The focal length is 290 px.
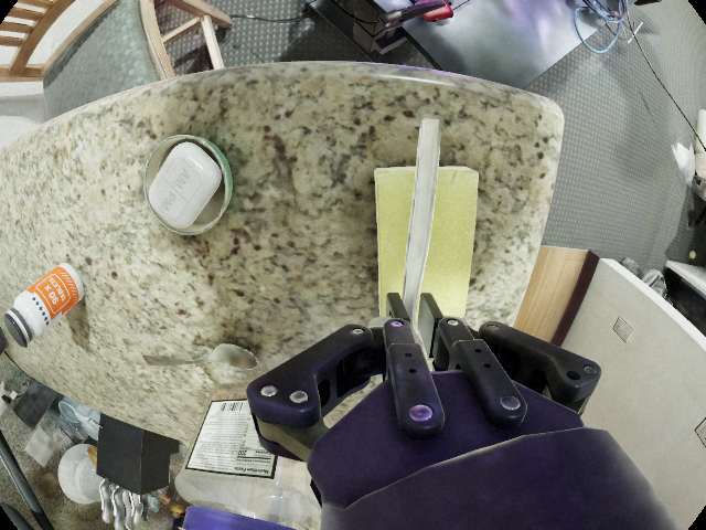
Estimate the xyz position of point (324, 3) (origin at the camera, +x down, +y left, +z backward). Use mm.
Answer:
(-913, 98, -741)

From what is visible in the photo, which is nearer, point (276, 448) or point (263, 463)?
point (276, 448)

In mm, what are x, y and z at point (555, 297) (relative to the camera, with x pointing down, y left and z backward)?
(186, -1156, -1399)

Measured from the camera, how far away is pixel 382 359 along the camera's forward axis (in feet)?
0.395

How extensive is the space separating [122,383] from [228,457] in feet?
0.862

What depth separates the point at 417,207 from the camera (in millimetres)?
140

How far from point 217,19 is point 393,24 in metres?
0.872

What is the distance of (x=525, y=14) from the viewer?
11.18 inches

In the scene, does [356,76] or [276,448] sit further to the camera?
[356,76]

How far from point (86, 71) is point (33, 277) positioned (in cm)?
50.0

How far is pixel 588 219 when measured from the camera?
1.184m

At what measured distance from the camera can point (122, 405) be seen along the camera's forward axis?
345 millimetres

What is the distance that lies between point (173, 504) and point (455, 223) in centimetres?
186.8

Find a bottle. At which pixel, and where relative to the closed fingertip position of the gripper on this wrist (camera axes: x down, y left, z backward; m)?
[42,309], offset (0.018, 0.341, -0.002)

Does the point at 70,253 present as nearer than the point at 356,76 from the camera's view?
No

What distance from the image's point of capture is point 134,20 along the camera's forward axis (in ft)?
1.164

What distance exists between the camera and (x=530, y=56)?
0.318 metres

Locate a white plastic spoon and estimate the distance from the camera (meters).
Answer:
(419, 224), 0.145 meters

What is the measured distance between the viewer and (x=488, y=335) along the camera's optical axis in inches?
4.47
